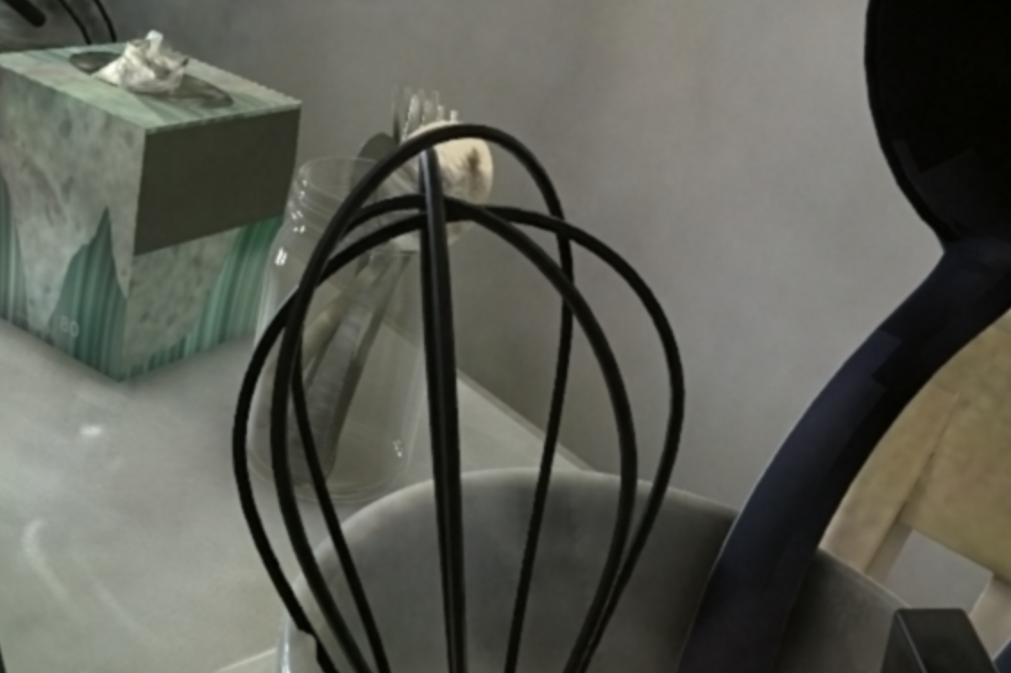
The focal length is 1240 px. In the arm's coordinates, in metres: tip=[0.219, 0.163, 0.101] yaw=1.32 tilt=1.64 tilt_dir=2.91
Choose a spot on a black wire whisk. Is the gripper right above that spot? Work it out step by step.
Black wire whisk: pixel (602, 611)
Spot straight below the gripper: below the picture
Offset right in the picture ≈ 0.026 m
Offset up in the picture ≈ 0.028 m
Picture right, in the arm's axes = (cos(yaw), sin(yaw)) = (cos(1.32), sin(1.32)) = (0.248, 0.969)
Picture up, in the arm's axes = (-sin(yaw), cos(yaw)) = (-0.969, 0.248)
Move = offset right * picture right + offset up * picture up = 0.026 * (0.248, 0.969) + 0.028 * (-0.969, 0.248) = (-0.021, 0.032) m
Goal = tip + move = (0.219, 0.163) + (-0.021, 0.032) = (0.198, 0.195) m
Length of the move = sqrt((-0.021)^2 + 0.032^2) = 0.038 m
Lined up (within 0.02 m)? 0.038 >= 0.02, so no
